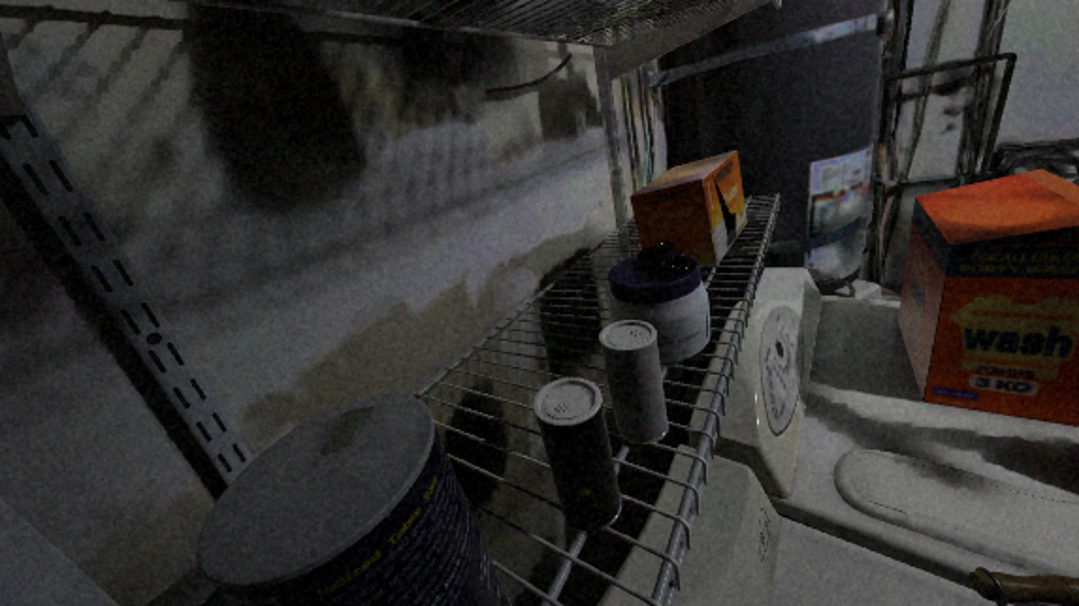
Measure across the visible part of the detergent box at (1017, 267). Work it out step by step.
Real span ≈ 39.9 cm
Endpoints: (996, 413), (1031, 171)
Span in the image = sqrt((1031 - 996)^2 + (413 - 171)^2) = 245 px
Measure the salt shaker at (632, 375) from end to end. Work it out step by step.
Real span ≈ 9.6 cm
Endpoints: (625, 319), (641, 444)
Span in the image = sqrt((641 - 625)^2 + (444 - 319)^2) = 126 px
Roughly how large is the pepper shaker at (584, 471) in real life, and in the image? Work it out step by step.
Real span ≈ 9.7 cm
Endpoints: (561, 378), (599, 530)
Span in the image = sqrt((599 - 561)^2 + (530 - 378)^2) = 157 px
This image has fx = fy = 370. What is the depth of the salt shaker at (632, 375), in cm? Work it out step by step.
Distance from the camera = focal length * real span / span in the image = 370 * 9.6 / 126 = 28.2 cm
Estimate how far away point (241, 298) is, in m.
0.316
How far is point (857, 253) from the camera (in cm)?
110.8
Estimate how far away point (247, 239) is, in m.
0.318
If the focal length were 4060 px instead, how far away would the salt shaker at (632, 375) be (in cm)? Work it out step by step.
Distance from the camera = focal length * real span / span in the image = 4060 * 9.6 / 126 = 309.3 cm
